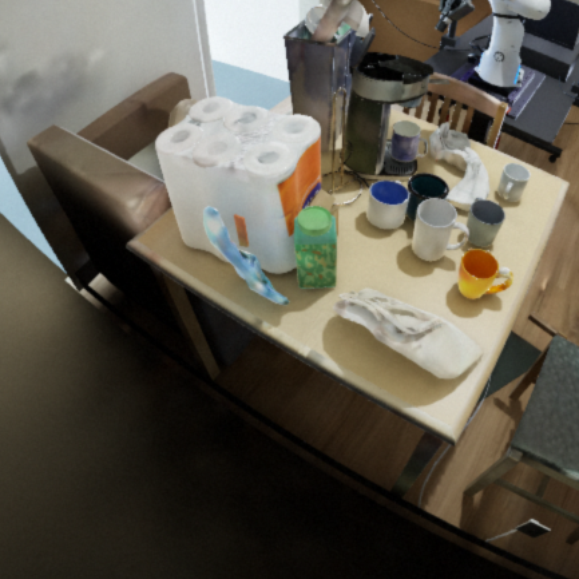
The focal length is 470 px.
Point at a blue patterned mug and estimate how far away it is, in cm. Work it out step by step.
Location: (400, 145)
Opposite edges: (409, 121), (409, 161)
Size in pixels = 161 − 121 = 40 px
Real size ≈ 11.6 cm
Depth = focal length × real size / size in pixels = 470 × 11.6 / 40 = 136.3 cm
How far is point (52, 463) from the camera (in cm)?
144.1
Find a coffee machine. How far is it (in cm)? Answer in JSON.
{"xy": [371, 88], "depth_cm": 105.7}
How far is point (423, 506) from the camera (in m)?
1.45
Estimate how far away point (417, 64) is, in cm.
109.5
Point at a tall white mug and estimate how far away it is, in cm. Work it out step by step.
Location: (441, 219)
Opposite edges: (421, 201), (446, 251)
Size in pixels = √((446 − 421)² + (251 − 201)²) = 56 px
Real size ≈ 13.2 cm
Depth = focal length × real size / size in pixels = 470 × 13.2 / 56 = 110.8 cm
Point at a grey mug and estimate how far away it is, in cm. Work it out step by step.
Location: (486, 233)
Opposite edges: (472, 243), (493, 201)
Size in pixels = √((493 − 472)² + (243 − 201)²) = 47 px
Real size ≈ 11.6 cm
Depth = focal length × real size / size in pixels = 470 × 11.6 / 47 = 116.0 cm
